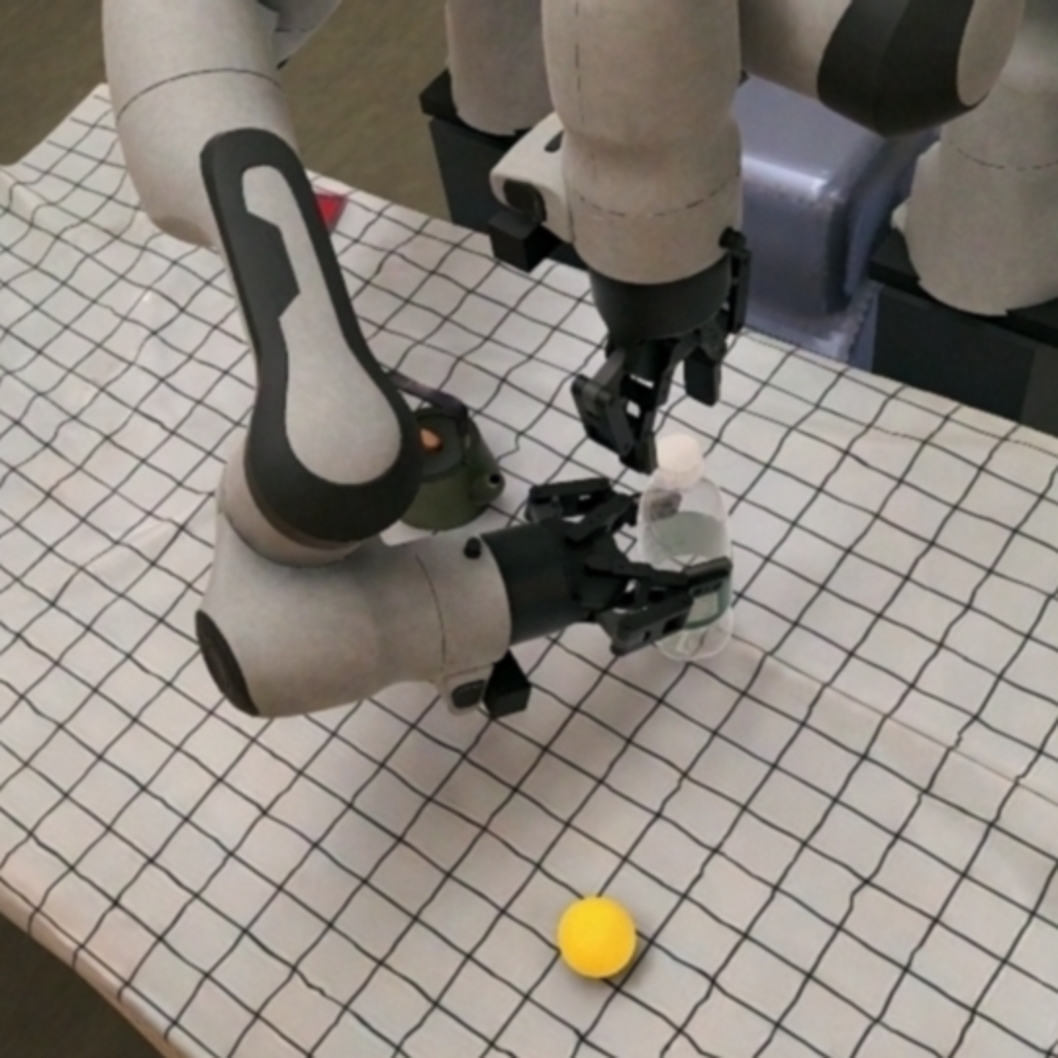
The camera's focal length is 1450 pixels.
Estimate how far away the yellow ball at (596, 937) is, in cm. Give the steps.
Physical span: about 5.0 cm
Edge pixels: (596, 897), (596, 977)
Apparent span = 977 - 897 = 80 px
Distance from the camera = focal length * physical span / apparent span = 1450 * 5.0 / 80 = 90.6 cm
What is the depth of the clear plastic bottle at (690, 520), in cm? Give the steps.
Physical span: about 6.0 cm
Edge pixels: (636, 527), (728, 516)
Apparent span = sqrt((728 - 636)^2 + (527 - 516)^2) = 93 px
Distance from the camera = focal length * physical span / apparent span = 1450 * 6.0 / 93 = 93.5 cm
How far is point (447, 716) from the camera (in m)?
1.079
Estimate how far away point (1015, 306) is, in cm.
117.6
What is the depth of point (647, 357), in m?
0.789
